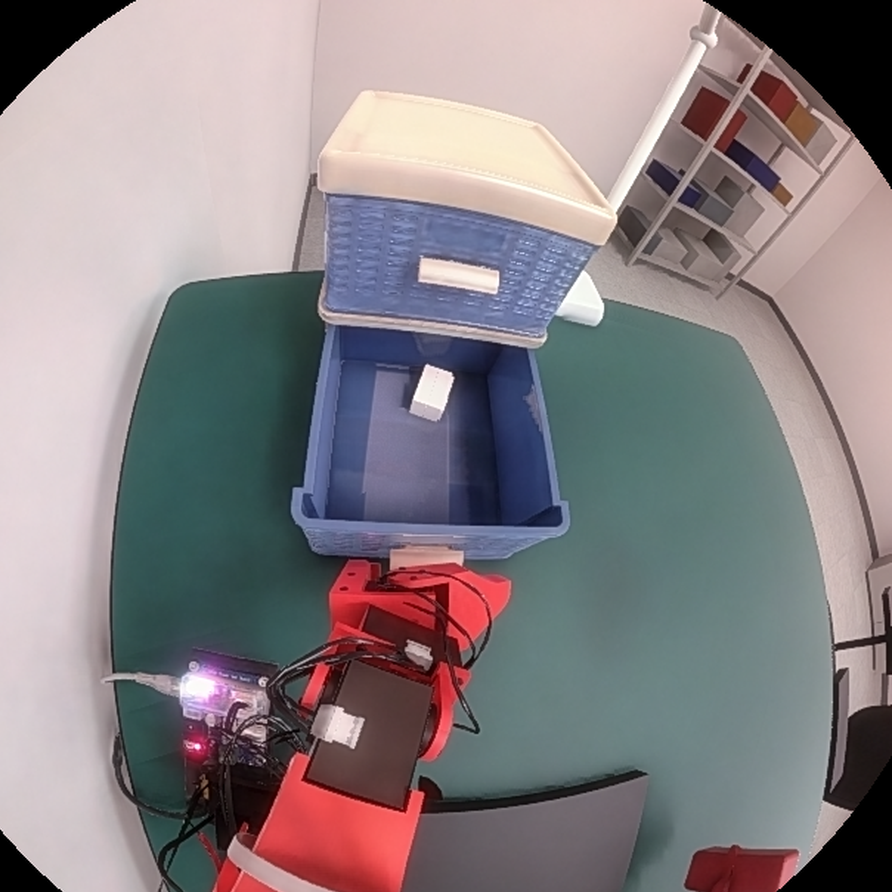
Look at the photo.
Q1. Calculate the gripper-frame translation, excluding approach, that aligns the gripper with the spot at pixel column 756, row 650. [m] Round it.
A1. right: 0.34, then down: 0.12

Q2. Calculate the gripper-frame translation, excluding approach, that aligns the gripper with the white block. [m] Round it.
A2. right: 0.01, then up: 0.11

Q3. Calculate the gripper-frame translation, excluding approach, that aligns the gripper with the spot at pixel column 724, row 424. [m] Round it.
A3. right: 0.35, then up: 0.10

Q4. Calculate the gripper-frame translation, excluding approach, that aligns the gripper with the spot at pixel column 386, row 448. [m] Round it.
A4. left: 0.01, then up: 0.06

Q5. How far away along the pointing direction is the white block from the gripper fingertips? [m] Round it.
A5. 0.05

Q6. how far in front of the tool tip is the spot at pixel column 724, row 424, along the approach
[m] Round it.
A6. 0.14

